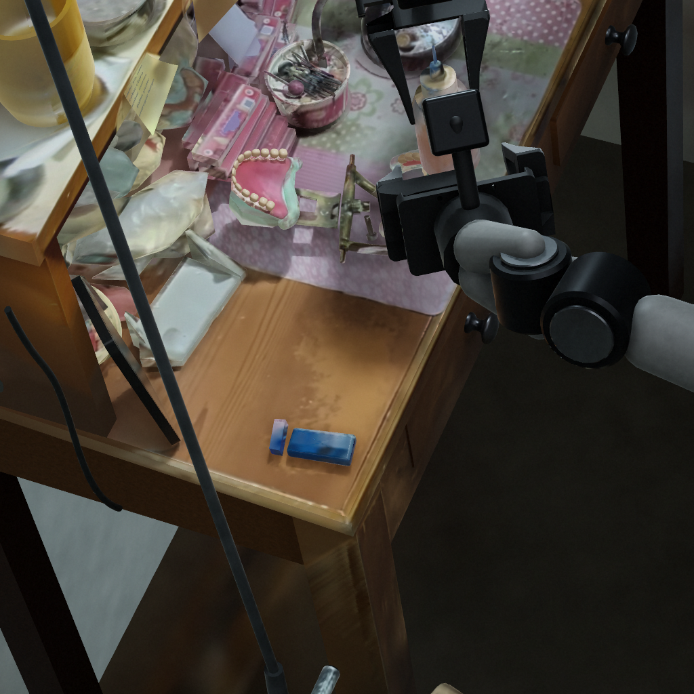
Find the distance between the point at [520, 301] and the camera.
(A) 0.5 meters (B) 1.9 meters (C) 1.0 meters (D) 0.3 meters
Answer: B
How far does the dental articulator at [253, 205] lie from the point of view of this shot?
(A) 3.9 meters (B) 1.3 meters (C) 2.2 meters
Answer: C
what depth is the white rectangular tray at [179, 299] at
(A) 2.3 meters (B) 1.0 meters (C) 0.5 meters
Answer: A
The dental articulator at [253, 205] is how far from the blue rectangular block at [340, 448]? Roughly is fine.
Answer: 0.2 meters
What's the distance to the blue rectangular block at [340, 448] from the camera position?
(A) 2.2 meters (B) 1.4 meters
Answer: A
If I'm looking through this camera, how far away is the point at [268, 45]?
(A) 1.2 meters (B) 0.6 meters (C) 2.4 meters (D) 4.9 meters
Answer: C
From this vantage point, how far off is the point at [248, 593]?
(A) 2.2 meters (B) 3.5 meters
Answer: A
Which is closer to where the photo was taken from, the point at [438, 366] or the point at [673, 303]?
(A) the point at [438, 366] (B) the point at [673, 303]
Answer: B
